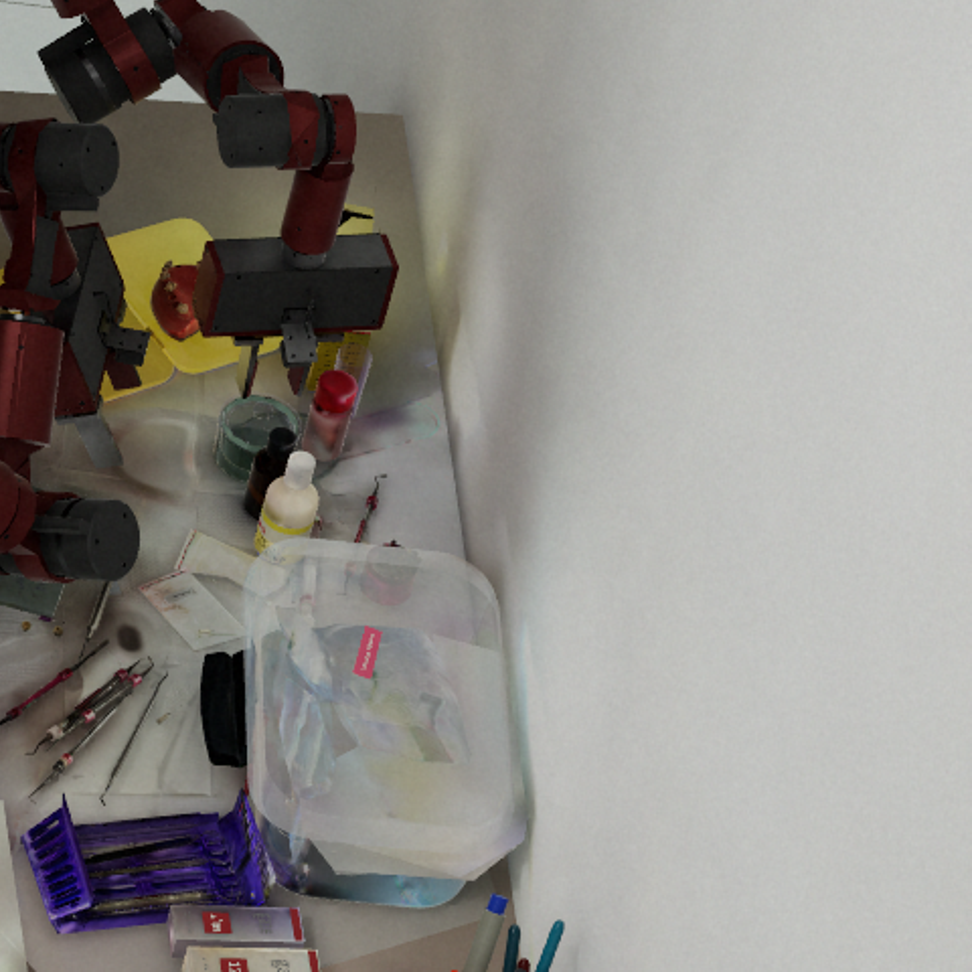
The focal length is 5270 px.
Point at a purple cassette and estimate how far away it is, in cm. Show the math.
Location: (86, 894)
Edges: (32, 866), (262, 841)
Size in pixels = √((262 - 32)² + (866 - 841)²) = 231 px
Actual size ≈ 18.9 cm
Distance from the camera = focal length · actual size / size in pixels = 5270 · 18.9 / 231 = 431.2 cm
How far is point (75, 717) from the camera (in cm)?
432.1
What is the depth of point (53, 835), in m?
4.192
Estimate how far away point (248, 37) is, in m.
4.437
